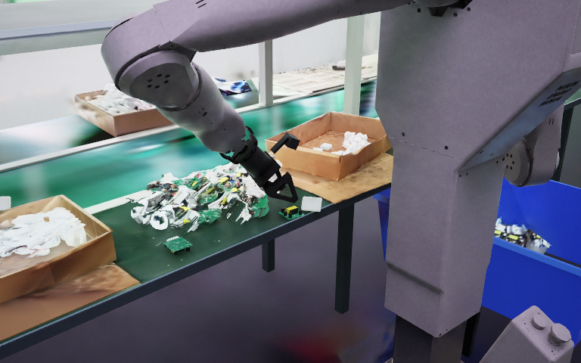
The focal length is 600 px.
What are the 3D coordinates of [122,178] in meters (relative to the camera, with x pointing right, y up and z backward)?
(-0.453, 0.007, -1.627)

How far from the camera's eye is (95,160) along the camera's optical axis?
1753mm

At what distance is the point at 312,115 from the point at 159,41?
1.404 meters

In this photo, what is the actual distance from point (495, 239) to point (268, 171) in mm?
572

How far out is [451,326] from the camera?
1.311 meters

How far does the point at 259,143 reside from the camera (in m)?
1.908

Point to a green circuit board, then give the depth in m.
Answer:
[290,212], 1.406 m

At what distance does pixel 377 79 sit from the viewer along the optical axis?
1.225 metres

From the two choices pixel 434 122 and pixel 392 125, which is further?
pixel 392 125

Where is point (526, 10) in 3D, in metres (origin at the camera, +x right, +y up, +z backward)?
(0.373, 0.269, -0.949)

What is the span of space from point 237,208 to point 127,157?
0.553m

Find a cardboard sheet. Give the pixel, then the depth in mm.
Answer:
(10, 324), 1018 mm

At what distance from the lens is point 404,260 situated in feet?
4.243

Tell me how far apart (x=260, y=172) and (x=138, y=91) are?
1.632 feet

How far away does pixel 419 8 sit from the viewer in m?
1.109

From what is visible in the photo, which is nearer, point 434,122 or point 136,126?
point 434,122

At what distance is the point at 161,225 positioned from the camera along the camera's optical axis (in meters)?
1.341

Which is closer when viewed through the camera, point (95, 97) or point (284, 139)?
point (284, 139)

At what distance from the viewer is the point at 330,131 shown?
2.006m
